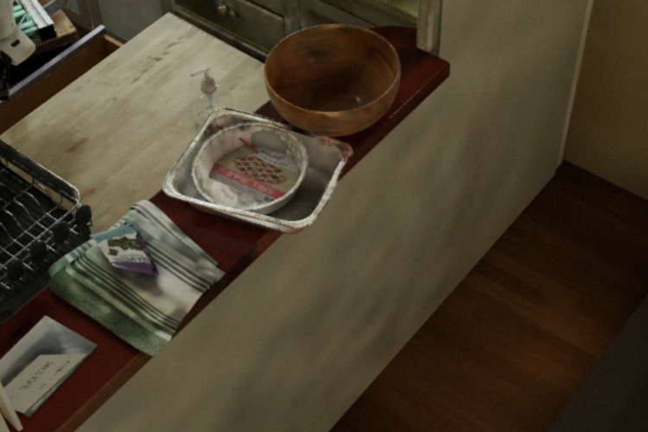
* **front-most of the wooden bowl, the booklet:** The booklet.
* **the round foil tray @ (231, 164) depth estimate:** 2.24 meters.
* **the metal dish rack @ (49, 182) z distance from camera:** 2.35 meters.
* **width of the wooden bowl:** 0.28 meters.
